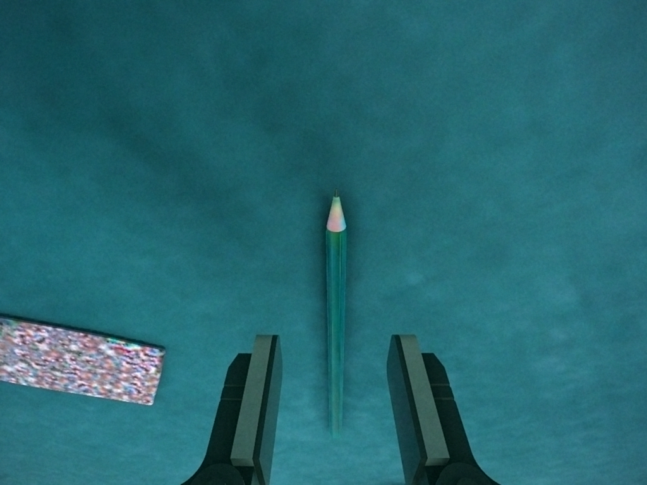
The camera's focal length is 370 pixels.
Are my finger tips less than 100 mm off from the pink patterned rectangle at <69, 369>?

No.

Where is the pencil left-right relative to the gripper fingers, and how far? Measure in millimetres. Answer in a sentence.

Laterally, the pencil lies away from the gripper tips by 2 mm to the right.

L/R offset to point <12, 227> from the tips? Measure in millimetres. Answer in a sentence.

To be in line with point <12, 227>, the fingertips should slide 122 mm to the left.

